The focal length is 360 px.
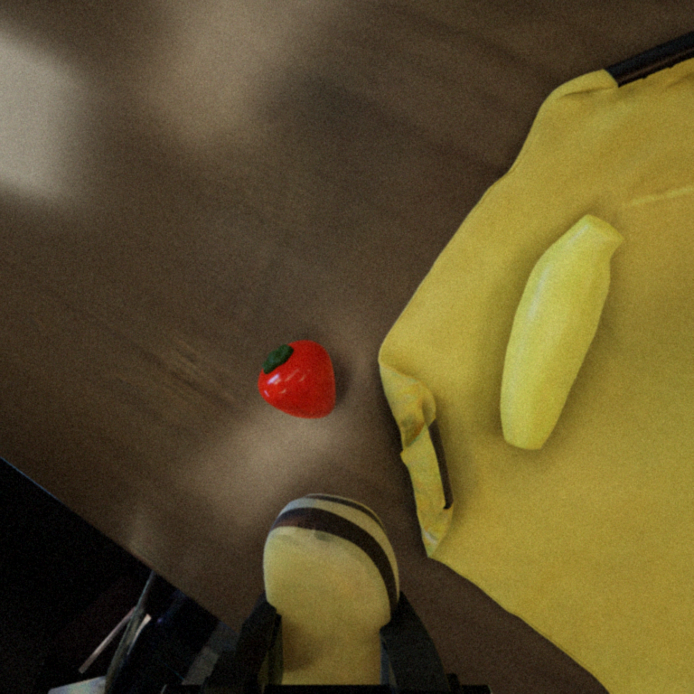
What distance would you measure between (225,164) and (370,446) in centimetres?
18.2

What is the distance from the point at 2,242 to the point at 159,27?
0.18 m

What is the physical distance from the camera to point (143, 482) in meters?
0.25

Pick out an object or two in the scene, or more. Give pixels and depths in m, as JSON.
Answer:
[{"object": "red toy strawberry", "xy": [299, 363], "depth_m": 0.173}, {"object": "yellow toy banana", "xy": [564, 272], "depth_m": 0.141}]

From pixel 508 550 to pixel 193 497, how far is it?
0.20 meters

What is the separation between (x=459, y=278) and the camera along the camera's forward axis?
0.18m

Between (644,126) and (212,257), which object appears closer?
(644,126)

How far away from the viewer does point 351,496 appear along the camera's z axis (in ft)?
0.71

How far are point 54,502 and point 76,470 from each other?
0.09 metres

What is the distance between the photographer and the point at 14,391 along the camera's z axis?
269 mm

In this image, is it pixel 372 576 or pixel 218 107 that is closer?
pixel 372 576

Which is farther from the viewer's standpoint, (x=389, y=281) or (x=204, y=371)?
(x=204, y=371)

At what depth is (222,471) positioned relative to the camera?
0.24m

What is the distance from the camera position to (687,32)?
0.14m

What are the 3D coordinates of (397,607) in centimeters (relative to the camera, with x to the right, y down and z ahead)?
(1.9, 9.7, 13.1)

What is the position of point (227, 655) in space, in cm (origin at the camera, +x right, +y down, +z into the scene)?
(-3.6, 9.4, 10.8)

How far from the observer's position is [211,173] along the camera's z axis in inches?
8.05

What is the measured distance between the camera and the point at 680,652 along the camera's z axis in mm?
185
